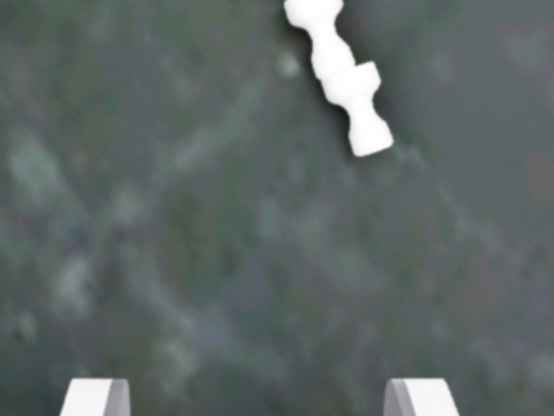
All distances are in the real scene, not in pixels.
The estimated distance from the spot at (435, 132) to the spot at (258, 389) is 5.9 cm.
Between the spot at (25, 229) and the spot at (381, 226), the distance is 6.8 cm.
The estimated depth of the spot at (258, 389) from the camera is 17.5 cm.
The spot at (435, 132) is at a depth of 17.5 cm.
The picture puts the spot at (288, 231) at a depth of 17.4 cm.
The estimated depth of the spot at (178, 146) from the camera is 17.3 cm.
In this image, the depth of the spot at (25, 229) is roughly 17.2 cm.
